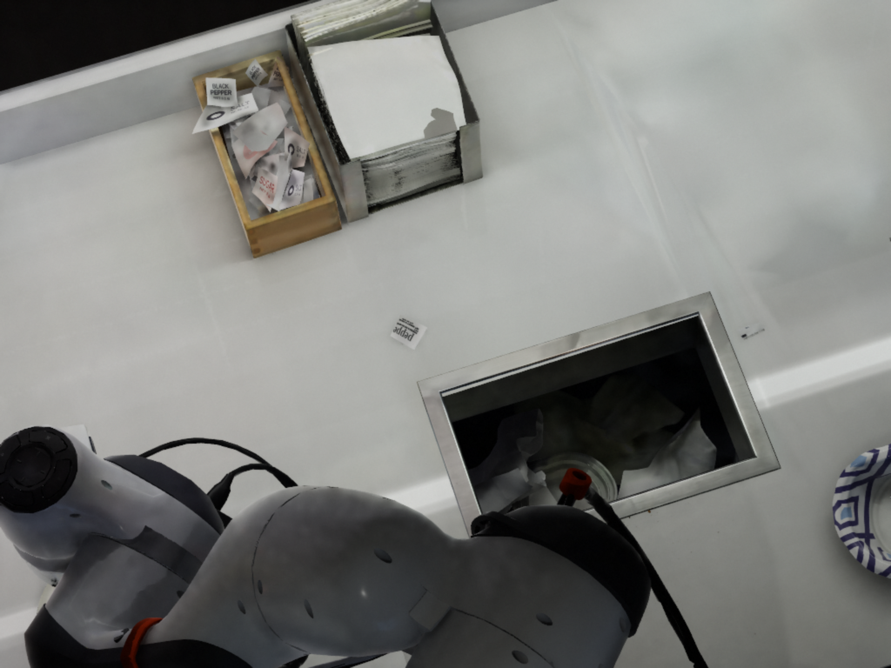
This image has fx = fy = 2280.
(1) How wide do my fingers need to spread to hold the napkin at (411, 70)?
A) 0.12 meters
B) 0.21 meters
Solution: A
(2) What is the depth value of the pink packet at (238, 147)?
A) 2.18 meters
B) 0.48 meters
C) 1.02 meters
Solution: A
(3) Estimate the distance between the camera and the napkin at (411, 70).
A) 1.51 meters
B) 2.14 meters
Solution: B
